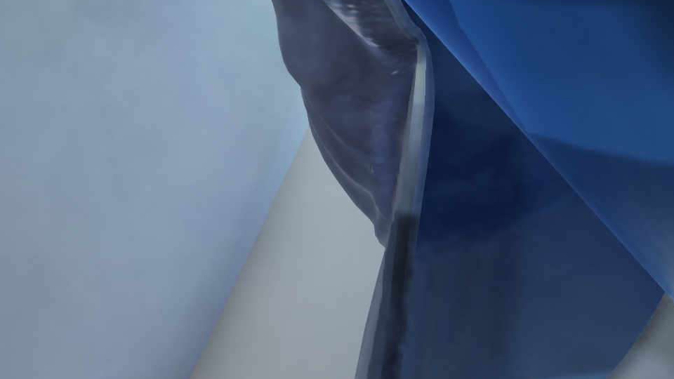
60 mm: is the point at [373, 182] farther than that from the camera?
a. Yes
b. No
a.
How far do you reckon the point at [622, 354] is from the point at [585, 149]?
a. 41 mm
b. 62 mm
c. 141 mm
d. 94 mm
c.
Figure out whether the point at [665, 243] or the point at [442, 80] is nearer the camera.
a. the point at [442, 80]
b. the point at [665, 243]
b.
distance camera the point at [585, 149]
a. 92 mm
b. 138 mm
a.
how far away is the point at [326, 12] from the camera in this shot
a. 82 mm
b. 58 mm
a.
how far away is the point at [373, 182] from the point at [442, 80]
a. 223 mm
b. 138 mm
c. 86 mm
c.
